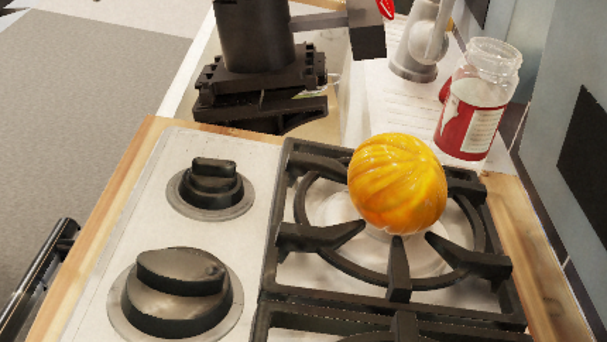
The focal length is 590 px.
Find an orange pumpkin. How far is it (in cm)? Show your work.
Pixel: (400, 178)
Edge pixels: (397, 132), (397, 234)
Apparent size = 234 - 132 = 102 px
Physical size ~ 5.5 cm
Distance from the camera = focal length * physical size / apparent size = 590 * 5.5 / 102 = 31.8 cm
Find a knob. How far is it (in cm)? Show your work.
Pixel: (216, 192)
Edge pixels: (178, 183), (242, 183)
Apparent size = 242 - 178 = 64 px
Physical size ~ 3.4 cm
Distance from the camera = focal length * physical size / apparent size = 590 * 3.4 / 64 = 31.3 cm
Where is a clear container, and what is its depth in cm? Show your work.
Pixel: (480, 108)
Edge pixels: (447, 95), (503, 113)
Apparent size = sqrt((503 - 447)**2 + (113 - 95)**2) = 59 px
Physical size ~ 4.1 cm
Distance from the camera = focal length * physical size / apparent size = 590 * 4.1 / 59 = 41.0 cm
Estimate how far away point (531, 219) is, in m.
0.41
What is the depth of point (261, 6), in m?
0.43
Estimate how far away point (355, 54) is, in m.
0.43
